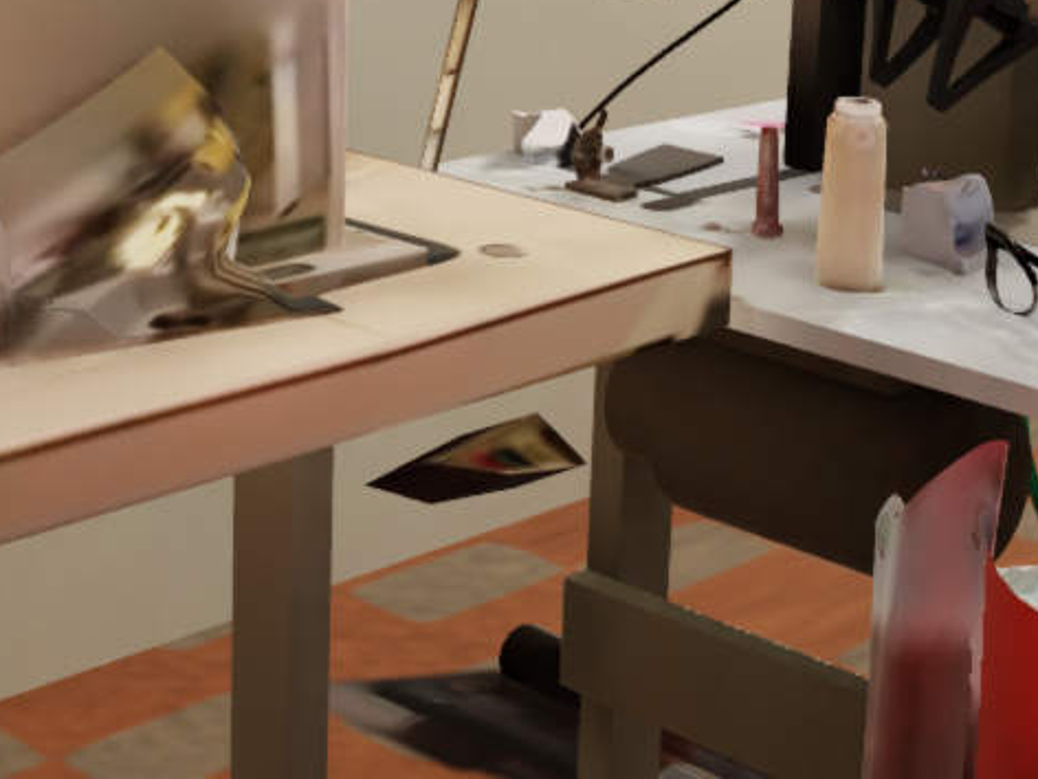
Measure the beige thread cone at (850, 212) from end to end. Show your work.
Real span ≈ 11.9 cm
Edge pixels: (846, 292), (857, 96)
Span in the image = √((857 - 846)² + (292 - 96)²) = 196 px
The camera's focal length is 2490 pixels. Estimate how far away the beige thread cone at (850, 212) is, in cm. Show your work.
Distance = focal length · real span / span in the image = 2490 · 11.9 / 196 = 151.2 cm
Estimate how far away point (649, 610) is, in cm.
185.4
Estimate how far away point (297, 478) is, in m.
1.59
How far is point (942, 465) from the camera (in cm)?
153.1
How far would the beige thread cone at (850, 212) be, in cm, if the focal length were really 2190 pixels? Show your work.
Distance = focal length · real span / span in the image = 2190 · 11.9 / 196 = 133.0 cm
